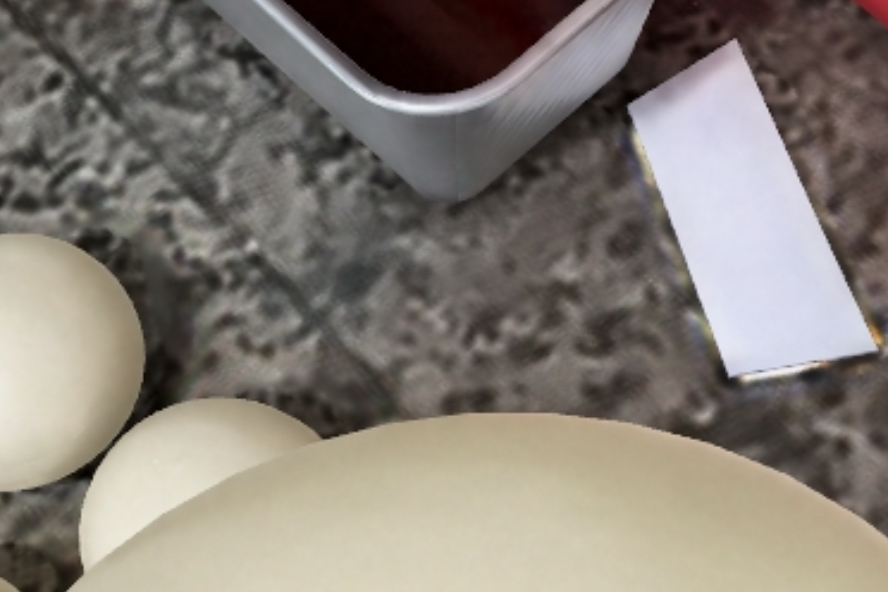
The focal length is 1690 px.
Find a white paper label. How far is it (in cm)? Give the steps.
Position in the image: (717, 187)
Opposite edges: (683, 251), (806, 194)
Size in pixels = √((806 − 683)² + (251 − 194)²) = 136 px
Actual size ≈ 3.0 cm
Depth = focal length × actual size ÷ size in pixels = 1690 × 3.0 ÷ 136 = 37.3 cm
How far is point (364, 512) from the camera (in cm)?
8.5
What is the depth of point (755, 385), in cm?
34.9
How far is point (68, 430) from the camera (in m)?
0.331
